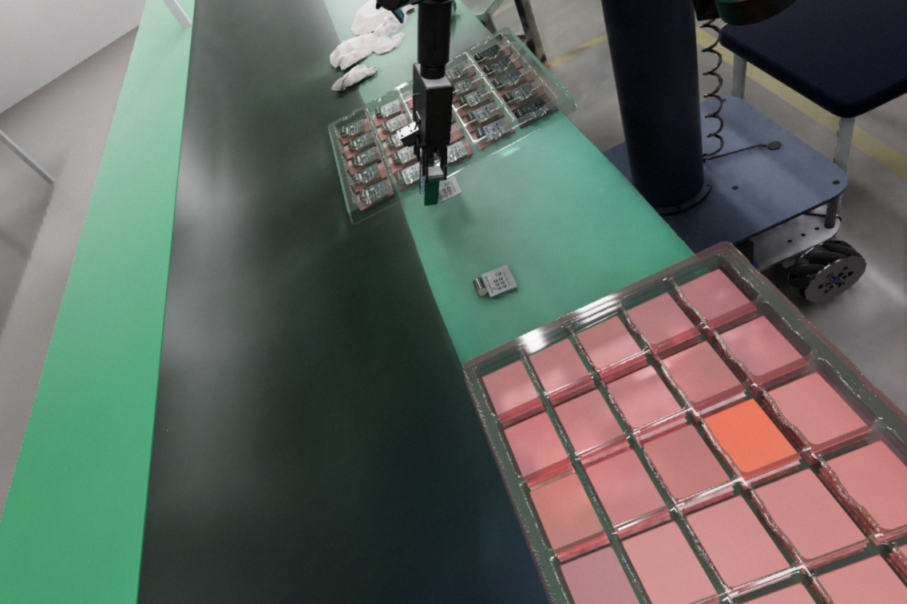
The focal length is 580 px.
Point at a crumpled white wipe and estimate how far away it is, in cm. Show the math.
Location: (347, 48)
Edges: (332, 65), (373, 35)
Span in the image = √((373 - 332)² + (65 - 35)²) = 51 px
Actual span ≈ 14.1 cm
Depth = focal length × actual span / span in the image = 580 × 14.1 / 51 = 160.4 cm
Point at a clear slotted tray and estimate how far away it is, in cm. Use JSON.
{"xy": [531, 65], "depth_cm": 116.2}
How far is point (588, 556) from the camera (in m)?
0.59
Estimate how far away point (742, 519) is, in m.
0.55
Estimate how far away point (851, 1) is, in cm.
135.2
